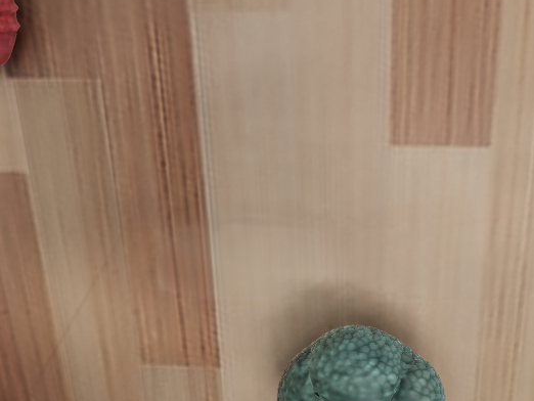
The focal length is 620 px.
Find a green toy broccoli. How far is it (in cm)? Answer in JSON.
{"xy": [361, 374], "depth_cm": 18.2}
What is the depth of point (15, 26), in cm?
18.1
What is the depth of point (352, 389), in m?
0.181
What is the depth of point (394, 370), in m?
0.185
